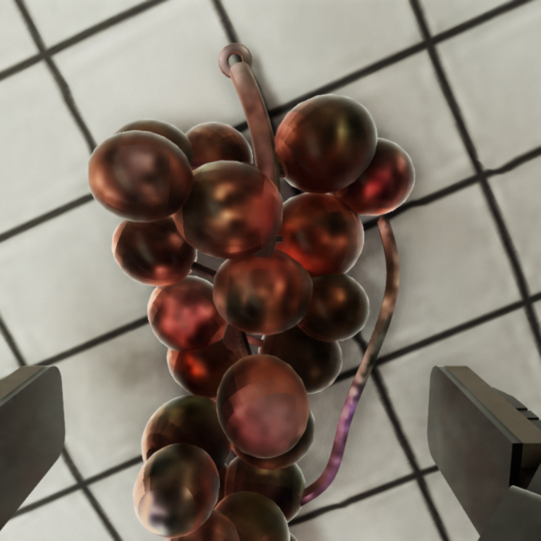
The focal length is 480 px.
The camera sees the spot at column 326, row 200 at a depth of 0.112 m.
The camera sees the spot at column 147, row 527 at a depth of 0.097 m.
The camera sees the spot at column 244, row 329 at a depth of 0.109 m.
